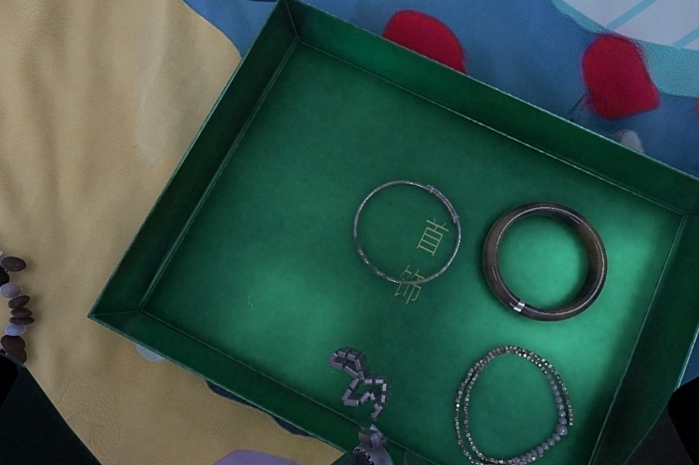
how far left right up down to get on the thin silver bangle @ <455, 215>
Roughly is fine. 5 cm right; 6 cm up.
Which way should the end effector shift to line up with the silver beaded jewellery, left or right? Right.
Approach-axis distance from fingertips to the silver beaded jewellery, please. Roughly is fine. Around 6 cm.
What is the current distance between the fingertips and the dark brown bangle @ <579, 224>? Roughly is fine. Around 18 cm.
